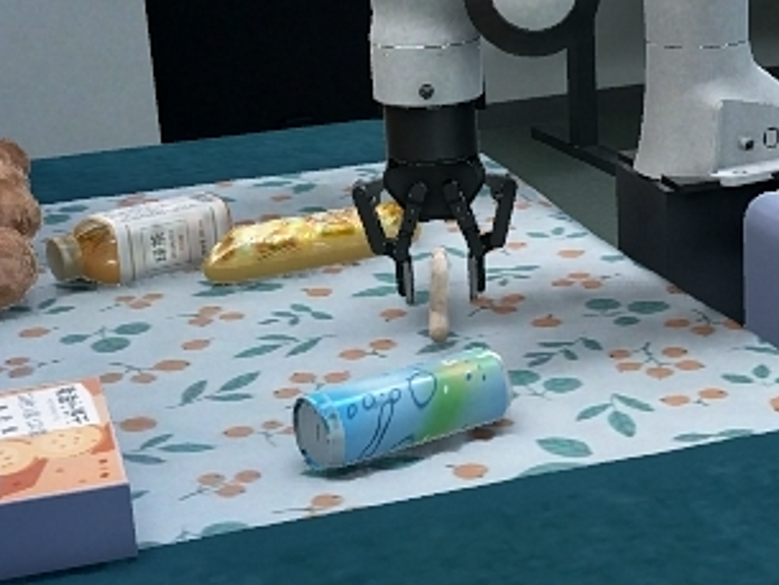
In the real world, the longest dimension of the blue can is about 0.15 metres.
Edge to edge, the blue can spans 0.05 metres.
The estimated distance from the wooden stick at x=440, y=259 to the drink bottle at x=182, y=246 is 0.24 metres.
